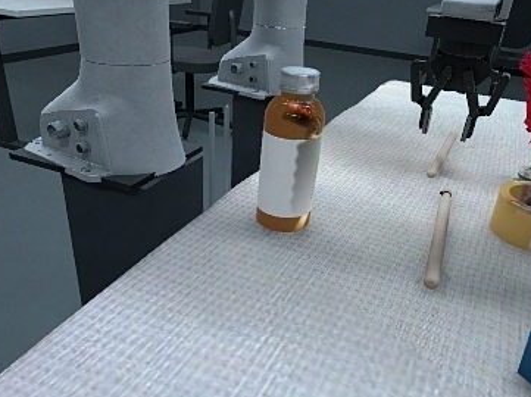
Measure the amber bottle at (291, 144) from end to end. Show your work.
Actual size ≈ 14.9 cm
Endpoints: (283, 232), (297, 94)
Size in pixels = sqrt((297 - 283)^2 + (232 - 94)^2) = 139 px
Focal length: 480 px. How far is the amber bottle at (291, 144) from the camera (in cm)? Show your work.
Depth = focal length * actual size / size in pixels = 480 * 14.9 / 139 = 51.5 cm
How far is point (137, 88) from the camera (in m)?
0.595
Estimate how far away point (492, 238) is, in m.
0.563
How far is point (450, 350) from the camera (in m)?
0.391
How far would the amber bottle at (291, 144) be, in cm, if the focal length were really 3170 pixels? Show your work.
Depth = focal length * actual size / size in pixels = 3170 * 14.9 / 139 = 339.8 cm
